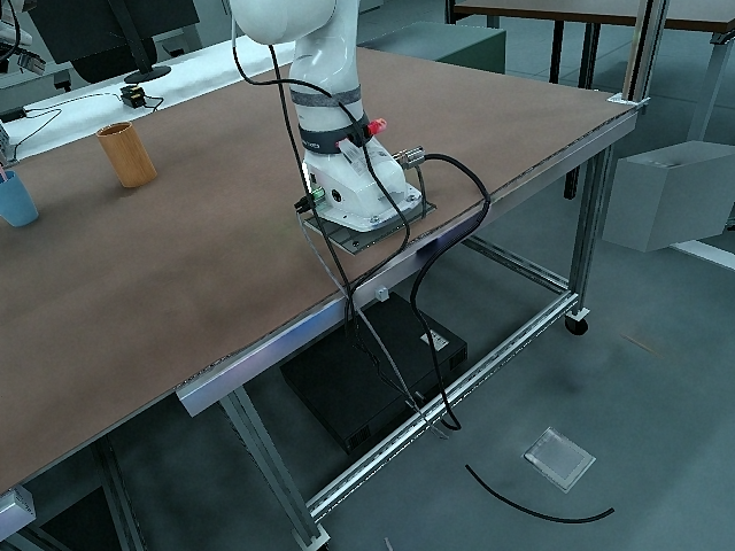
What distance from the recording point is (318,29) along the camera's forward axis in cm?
71.1

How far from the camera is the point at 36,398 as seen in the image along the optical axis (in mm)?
627

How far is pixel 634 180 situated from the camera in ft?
5.336

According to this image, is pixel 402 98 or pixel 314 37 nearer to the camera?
pixel 314 37

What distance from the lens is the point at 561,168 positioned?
931 millimetres

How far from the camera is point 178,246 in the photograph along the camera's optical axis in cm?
86.9

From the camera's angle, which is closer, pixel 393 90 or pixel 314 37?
pixel 314 37

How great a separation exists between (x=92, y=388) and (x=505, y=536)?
3.114 ft

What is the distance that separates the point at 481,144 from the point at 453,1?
4.625ft

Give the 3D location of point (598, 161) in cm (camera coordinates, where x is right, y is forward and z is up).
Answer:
(55.6, 112.3, 27.5)

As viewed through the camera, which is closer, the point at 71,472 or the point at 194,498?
the point at 194,498

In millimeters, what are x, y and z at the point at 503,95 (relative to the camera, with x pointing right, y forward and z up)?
(344, 1180, 454)

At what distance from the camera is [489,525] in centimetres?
111.2

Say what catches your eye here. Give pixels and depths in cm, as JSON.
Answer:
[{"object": "brown bamboo cup", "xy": [116, 141], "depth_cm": 102.9}]

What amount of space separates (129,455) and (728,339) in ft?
6.046

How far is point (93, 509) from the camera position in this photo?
121.4 cm

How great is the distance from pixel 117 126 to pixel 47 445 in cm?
78.3

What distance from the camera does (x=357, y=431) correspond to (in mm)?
1276
